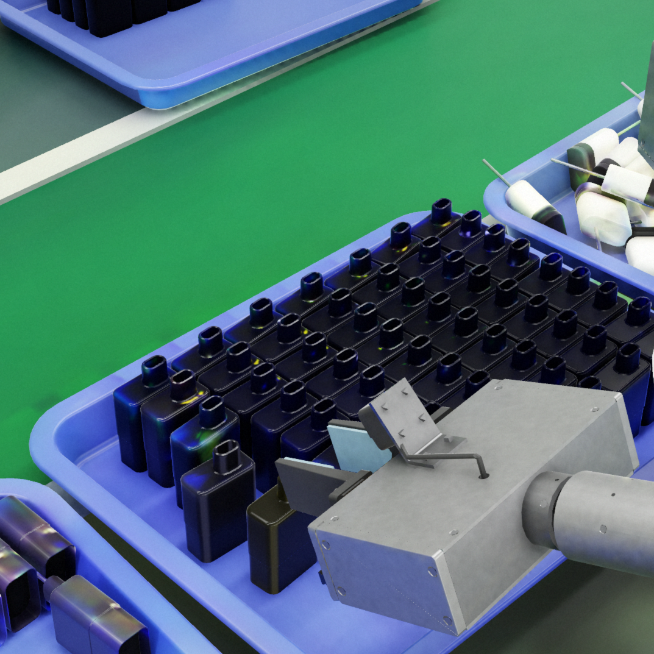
What is the depth value of point x=167, y=97 (cm)? Roughly is fine. Spell it out. one hundred thirty-one centimetres
which one is more distant point x=614, y=357 or point x=358, y=542 point x=614, y=357
Distance from the black rectangular case @ x=225, y=508 to point x=65, y=528 (cm)? Roughly is fine. Spell it out. nine centimetres
Need the farther of point x=418, y=227 and point x=65, y=528 from the camera. point x=418, y=227
Is the black rectangular case @ x=225, y=508 at less than 200 centimetres from the camera? Return a boolean. true
